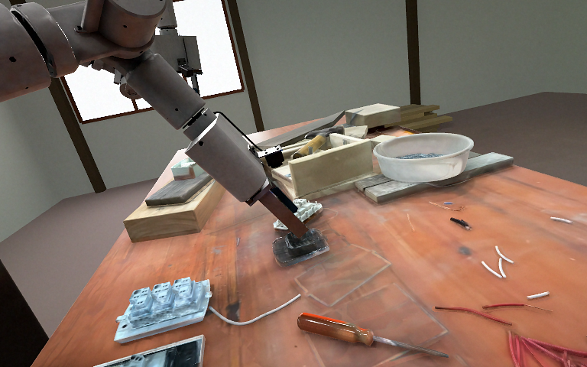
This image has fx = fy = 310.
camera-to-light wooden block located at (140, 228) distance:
0.60 m.
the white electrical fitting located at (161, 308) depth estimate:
0.38 m.
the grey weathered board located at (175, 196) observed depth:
0.62 m.
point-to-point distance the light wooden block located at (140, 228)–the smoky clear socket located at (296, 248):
0.33 m.
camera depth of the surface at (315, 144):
0.77 m.
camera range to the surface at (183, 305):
0.38 m.
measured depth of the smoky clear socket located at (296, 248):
0.46 m.
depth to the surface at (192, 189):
0.65 m.
